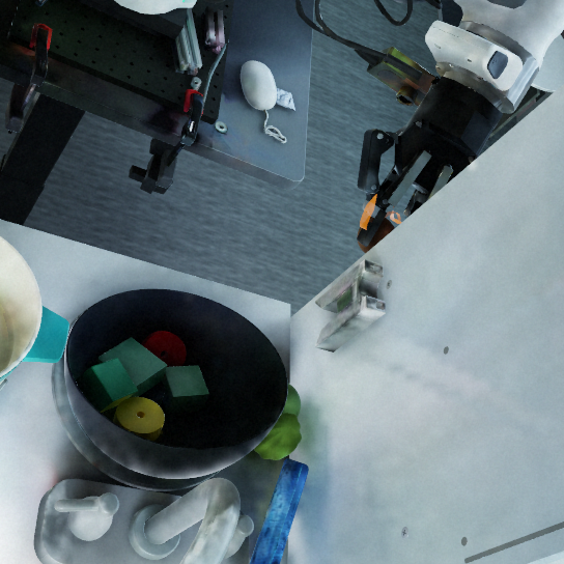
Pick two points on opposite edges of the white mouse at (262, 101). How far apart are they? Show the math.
Actual size ≈ 12.2 cm
Edge pixels: (252, 61), (271, 135)
Size in the image = √((271 - 252)² + (135 - 61)²) = 76 px
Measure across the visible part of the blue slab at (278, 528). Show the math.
Actual size ≈ 2.0 cm
Edge pixels: (262, 523), (289, 532)
Size in the image = √((289 - 262)² + (532 - 523)²) = 28 px
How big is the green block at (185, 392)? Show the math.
Actual size ≈ 3.7 cm
Edge pixels: (183, 366), (187, 411)
Size in the image = √((187 - 183)² + (411 - 366)²) = 45 px
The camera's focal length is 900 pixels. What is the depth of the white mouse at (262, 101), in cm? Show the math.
Distance = focal length · actual size / size in the image = 900 · 12.2 / 76 = 144.5 cm
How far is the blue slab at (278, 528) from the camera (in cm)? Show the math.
Distance = focal length · actual size / size in the image = 900 · 2.0 / 28 = 64.3 cm
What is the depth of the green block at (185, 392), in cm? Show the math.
Distance = focal length · actual size / size in the image = 900 · 3.7 / 45 = 74.0 cm
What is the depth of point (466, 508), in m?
0.545
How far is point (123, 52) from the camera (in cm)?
127.6
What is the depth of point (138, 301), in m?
0.740
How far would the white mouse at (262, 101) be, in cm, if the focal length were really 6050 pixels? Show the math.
Distance = focal length · actual size / size in the image = 6050 · 12.2 / 76 = 971.2 cm
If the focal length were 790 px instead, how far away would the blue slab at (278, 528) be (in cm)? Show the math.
Distance = focal length · actual size / size in the image = 790 · 2.0 / 28 = 56.4 cm
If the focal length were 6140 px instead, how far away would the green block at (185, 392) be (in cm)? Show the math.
Distance = focal length · actual size / size in the image = 6140 · 3.7 / 45 = 504.8 cm
